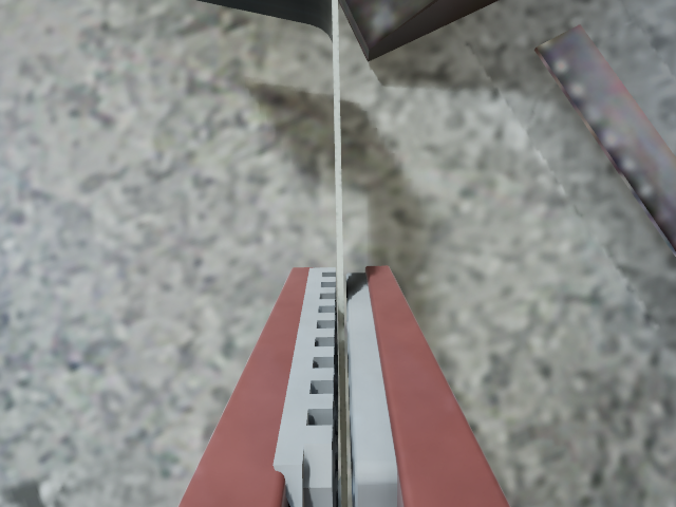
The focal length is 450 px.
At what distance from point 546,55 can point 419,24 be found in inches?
1.10

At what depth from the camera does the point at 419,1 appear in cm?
8.4

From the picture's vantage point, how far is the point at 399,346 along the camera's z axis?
0.046 meters

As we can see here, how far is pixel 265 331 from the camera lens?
0.164 feet

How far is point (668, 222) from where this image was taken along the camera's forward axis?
9.2cm

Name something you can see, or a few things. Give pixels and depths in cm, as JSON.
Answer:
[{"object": "bent metal strip", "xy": [300, 10], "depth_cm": 7.9}]

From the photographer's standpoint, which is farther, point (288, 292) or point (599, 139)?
point (599, 139)

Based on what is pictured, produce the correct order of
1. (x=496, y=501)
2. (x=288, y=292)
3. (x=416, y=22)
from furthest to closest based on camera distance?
1. (x=416, y=22)
2. (x=288, y=292)
3. (x=496, y=501)

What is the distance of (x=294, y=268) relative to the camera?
0.228 ft

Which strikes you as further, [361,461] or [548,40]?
[548,40]

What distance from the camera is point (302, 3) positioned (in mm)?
77

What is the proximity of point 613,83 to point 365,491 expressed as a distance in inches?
3.84

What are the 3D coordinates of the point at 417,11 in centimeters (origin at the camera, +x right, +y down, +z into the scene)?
(1.5, -4.6, 8.5)

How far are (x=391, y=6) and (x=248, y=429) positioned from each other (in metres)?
0.082

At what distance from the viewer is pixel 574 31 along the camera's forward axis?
0.093 m

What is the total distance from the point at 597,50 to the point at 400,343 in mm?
84

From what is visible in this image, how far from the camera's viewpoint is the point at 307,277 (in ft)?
0.216

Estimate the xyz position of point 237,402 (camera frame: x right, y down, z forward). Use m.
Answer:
(-0.009, 0.013, 0.038)
